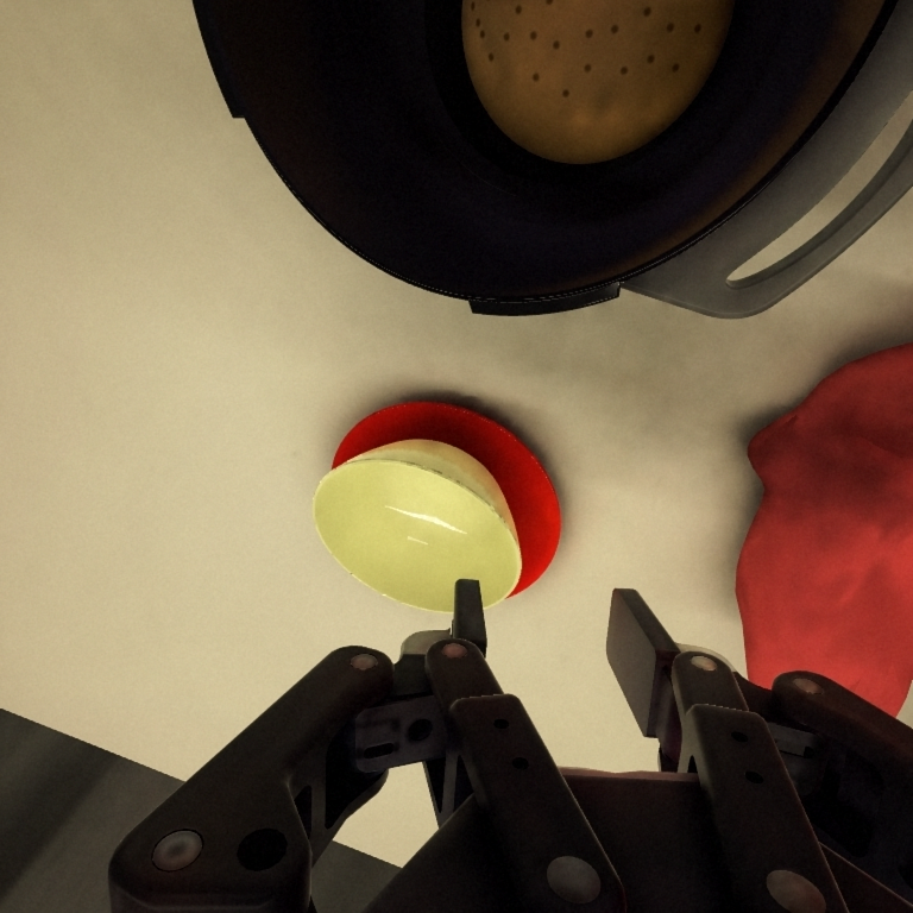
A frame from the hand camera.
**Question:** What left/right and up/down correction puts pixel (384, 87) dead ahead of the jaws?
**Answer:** 4.5 centimetres to the left, then 14.7 centimetres up

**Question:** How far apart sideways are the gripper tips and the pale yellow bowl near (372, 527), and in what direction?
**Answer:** 6.0 centimetres to the left

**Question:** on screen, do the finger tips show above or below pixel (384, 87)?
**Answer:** below

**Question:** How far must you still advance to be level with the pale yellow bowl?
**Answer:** 8.0 centimetres

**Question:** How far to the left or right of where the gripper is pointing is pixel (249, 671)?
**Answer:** 15.3 centimetres to the left

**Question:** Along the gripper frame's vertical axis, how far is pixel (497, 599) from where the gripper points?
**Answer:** 2.0 centimetres down

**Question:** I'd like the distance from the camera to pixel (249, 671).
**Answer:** 36.4 centimetres

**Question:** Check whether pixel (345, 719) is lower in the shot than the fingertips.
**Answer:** yes

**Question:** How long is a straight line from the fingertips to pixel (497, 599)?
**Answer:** 5.5 centimetres

